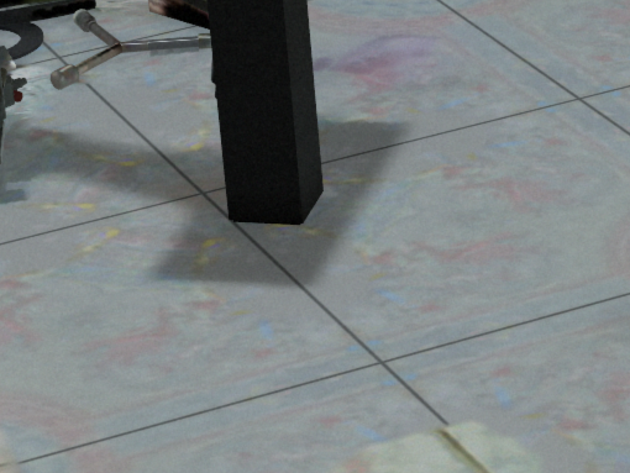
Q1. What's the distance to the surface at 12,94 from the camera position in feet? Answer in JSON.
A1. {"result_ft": 8}

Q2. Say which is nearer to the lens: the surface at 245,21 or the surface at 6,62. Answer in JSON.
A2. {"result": "surface at 245,21"}

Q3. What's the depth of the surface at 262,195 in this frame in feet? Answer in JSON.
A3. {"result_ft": 7}

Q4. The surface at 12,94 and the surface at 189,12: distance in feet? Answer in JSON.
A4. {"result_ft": 1}

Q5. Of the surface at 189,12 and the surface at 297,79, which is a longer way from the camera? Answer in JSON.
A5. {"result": "surface at 189,12"}

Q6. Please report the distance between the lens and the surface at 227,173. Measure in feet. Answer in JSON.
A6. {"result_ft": 7}

